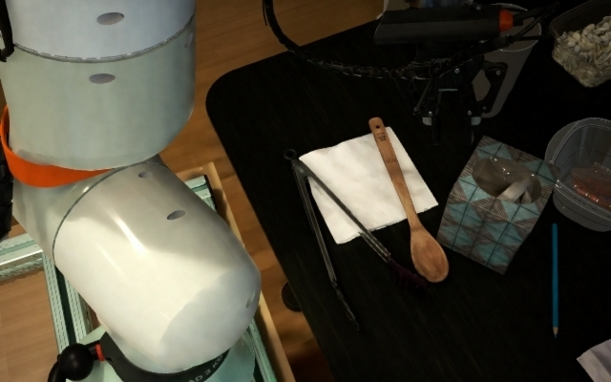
<question>Planning a pinch grasp: is the tissue box at <468, 221> narrower than the 20 centimetres finger gap?</question>
<answer>yes</answer>
<question>Tell me how far into the scene the wooden spoon sits, measured from the camera. (in cm) Number only.</question>
<answer>95</answer>
<question>what length is the tissue box at <468, 221>
(in cm) Number only.</question>
<answer>17</answer>
<question>Range to the blue pencil? (in cm) Number only.</question>
<answer>96</answer>
<question>Find the depth of the tissue box at <468, 221>. (in cm) Number only.</question>
<answer>88</answer>
